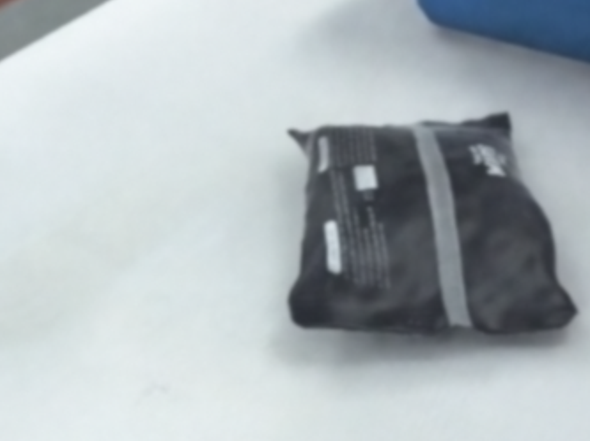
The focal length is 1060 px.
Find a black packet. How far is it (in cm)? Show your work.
Pixel: (406, 224)
Edges: (303, 238), (549, 220)
Size in the image = √((549 − 303)² + (238 − 220)²) = 247 px
True size ≈ 8.2 cm
Distance from the camera = focal length × true size ÷ size in the image = 1060 × 8.2 ÷ 247 = 35.2 cm
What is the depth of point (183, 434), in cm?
33.1
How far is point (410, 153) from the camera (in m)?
0.380
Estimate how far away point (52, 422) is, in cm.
34.6
